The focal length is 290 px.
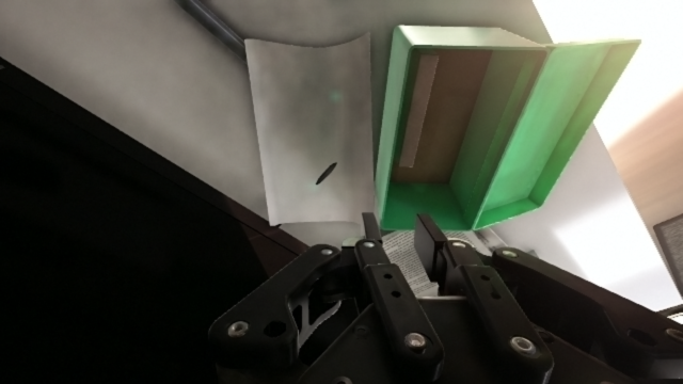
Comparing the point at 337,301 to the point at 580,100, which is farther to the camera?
the point at 580,100

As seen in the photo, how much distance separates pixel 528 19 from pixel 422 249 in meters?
0.178

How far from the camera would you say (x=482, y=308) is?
8.0 centimetres

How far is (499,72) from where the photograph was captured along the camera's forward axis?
0.200 meters

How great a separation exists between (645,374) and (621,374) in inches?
0.47

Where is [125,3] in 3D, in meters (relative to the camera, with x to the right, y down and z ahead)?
(-0.145, -0.126, 0.195)

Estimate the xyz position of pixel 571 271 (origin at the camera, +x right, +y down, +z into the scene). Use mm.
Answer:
(300, 104, 379)

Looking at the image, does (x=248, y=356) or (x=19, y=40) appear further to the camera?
(x=19, y=40)

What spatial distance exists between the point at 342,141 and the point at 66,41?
0.696 ft

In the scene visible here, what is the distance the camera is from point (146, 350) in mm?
152

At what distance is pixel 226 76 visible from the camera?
8.83 inches

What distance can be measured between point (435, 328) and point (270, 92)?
0.635ft

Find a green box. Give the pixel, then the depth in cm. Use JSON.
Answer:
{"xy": [496, 81], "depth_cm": 20.3}

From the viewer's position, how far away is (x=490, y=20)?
0.200 m

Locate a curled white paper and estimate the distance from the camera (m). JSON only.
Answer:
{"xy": [298, 139], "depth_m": 0.239}

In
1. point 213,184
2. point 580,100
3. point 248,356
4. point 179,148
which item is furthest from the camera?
point 213,184

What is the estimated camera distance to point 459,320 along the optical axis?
85 mm

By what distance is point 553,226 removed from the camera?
0.326m

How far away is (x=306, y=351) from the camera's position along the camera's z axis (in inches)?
8.68
